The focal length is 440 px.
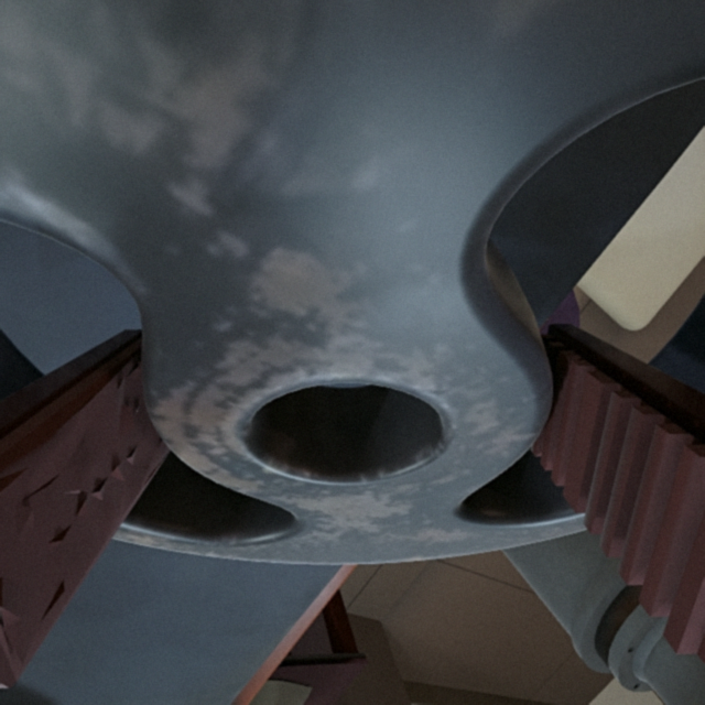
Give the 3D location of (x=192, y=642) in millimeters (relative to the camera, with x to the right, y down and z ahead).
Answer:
(-73, 132, 199)

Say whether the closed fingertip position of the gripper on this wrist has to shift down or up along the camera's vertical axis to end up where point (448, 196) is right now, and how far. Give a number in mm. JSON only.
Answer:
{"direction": "up", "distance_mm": 19}

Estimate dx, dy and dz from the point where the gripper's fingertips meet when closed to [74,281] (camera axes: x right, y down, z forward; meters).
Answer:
(-0.082, -0.027, 0.052)

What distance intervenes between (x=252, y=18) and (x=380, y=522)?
0.093 meters

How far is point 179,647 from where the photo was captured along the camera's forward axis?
198 mm

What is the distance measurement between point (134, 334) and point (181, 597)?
0.163m

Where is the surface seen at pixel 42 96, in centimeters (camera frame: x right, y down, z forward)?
(-2.1, -1.8, 3.0)

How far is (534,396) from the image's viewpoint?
0.197ft

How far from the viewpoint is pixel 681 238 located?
3.495 ft

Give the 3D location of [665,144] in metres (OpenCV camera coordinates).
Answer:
(0.121, -0.080, 0.169)

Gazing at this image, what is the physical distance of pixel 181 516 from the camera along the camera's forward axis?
0.349ft

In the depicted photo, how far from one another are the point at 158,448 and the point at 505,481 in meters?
0.079

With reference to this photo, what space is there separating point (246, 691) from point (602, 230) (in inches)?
11.47

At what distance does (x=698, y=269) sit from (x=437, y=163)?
1539mm

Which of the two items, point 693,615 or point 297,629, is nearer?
point 693,615

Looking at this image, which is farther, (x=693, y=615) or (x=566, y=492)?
(x=566, y=492)

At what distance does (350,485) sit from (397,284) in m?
0.050

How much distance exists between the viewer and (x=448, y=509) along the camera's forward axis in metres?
0.093

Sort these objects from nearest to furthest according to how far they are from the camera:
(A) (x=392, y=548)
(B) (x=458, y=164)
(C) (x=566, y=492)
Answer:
1. (B) (x=458, y=164)
2. (C) (x=566, y=492)
3. (A) (x=392, y=548)

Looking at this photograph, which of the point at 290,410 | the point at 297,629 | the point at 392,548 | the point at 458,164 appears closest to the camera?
the point at 458,164

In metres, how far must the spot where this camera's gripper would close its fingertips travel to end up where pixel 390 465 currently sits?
0.016

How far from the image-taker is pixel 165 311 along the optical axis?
0.152 feet

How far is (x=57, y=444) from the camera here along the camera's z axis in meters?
0.047

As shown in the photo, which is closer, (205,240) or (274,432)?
(205,240)

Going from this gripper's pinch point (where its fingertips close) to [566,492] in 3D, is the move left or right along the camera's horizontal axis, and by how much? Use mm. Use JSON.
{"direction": "right", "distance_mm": 32}

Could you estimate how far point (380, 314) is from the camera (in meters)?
0.047

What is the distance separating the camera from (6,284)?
0.125 metres
